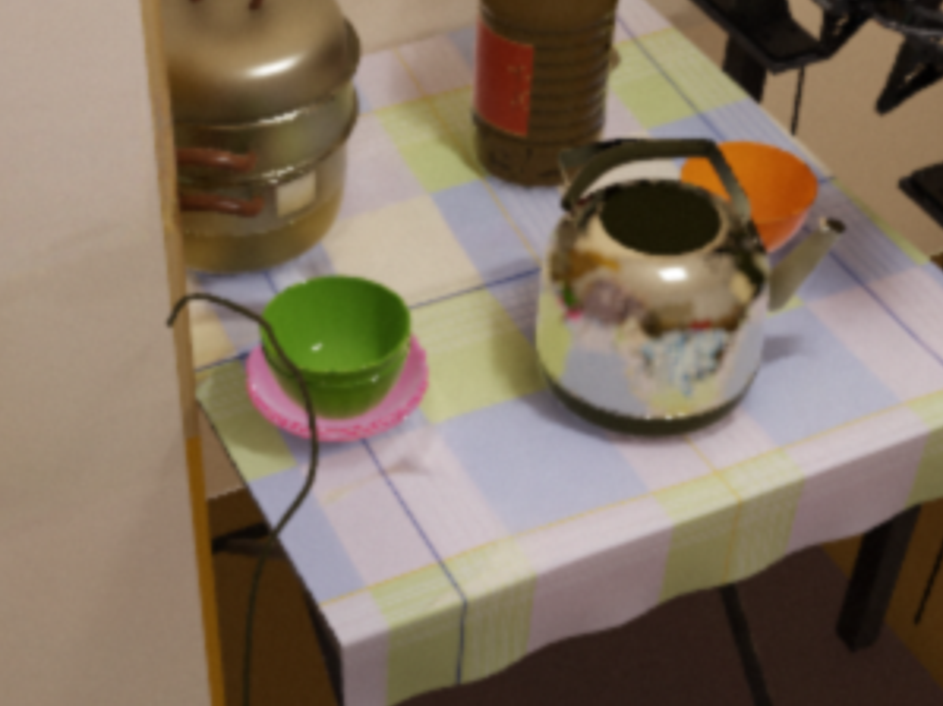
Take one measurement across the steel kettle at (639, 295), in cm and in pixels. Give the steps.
Real size ≈ 30.1 cm
Opposite edges: (570, 412), (724, 154)
Size in the image = √((724 − 570)² + (412 − 154)²) = 300 px
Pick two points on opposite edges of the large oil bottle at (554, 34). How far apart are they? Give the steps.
Real size ≈ 15.3 cm
Opposite edges: (476, 25), (614, 41)
Size in the image = √((614 − 476)² + (41 − 25)²) = 139 px
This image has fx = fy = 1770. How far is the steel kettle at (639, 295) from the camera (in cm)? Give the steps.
Depth = focal length × real size / size in the image = 1770 × 30.1 / 300 = 177.6 cm
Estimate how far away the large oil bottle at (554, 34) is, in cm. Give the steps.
Depth = focal length × real size / size in the image = 1770 × 15.3 / 139 = 194.8 cm
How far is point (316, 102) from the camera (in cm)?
183.9
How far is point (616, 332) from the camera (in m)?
1.678
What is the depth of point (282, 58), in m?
1.796
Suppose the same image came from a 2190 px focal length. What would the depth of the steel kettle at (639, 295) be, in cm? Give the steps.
Depth = focal length × real size / size in the image = 2190 × 30.1 / 300 = 219.7 cm
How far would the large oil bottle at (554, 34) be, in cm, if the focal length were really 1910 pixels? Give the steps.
Depth = focal length × real size / size in the image = 1910 × 15.3 / 139 = 210.2 cm
